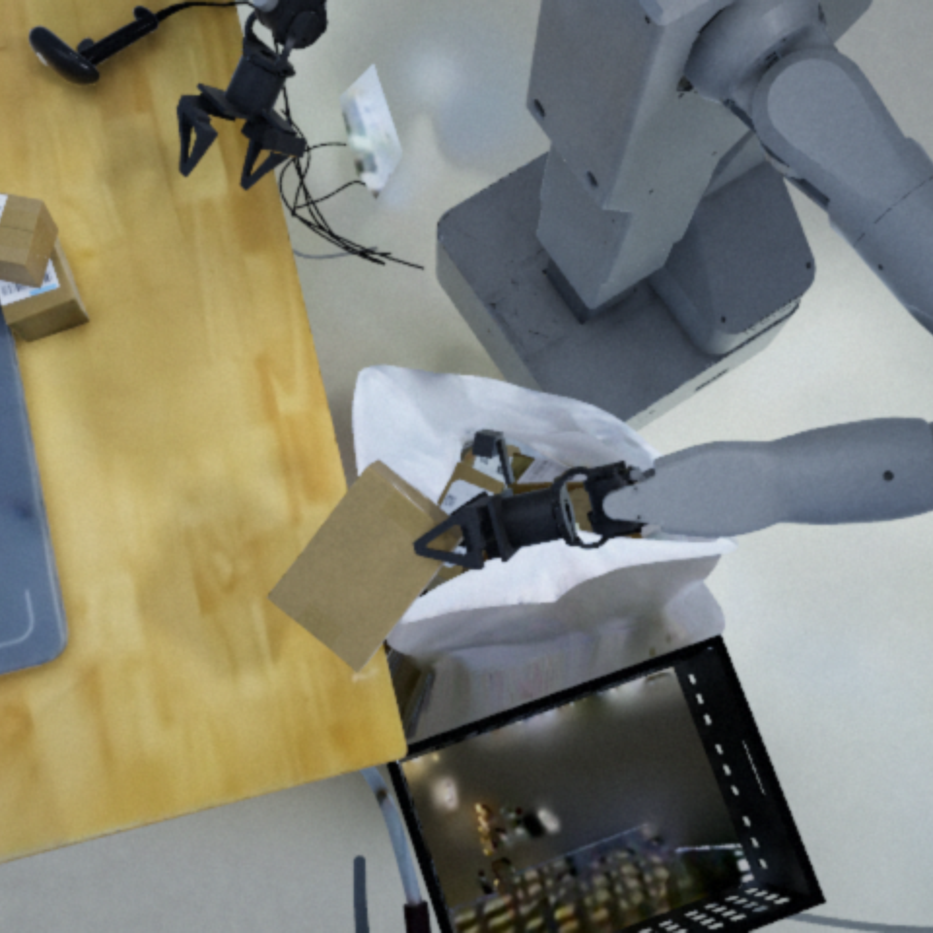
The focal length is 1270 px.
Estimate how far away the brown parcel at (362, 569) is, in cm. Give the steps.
Actual size ≈ 19.5 cm
Opposite edges: (313, 634), (422, 494)
Size in pixels = √((422 − 313)² + (634 − 494)²) = 177 px
Distance from the camera = focal length × actual size ÷ size in pixels = 1270 × 19.5 ÷ 177 = 139.9 cm
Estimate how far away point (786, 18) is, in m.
1.301
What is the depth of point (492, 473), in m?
2.006
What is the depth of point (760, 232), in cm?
210.5
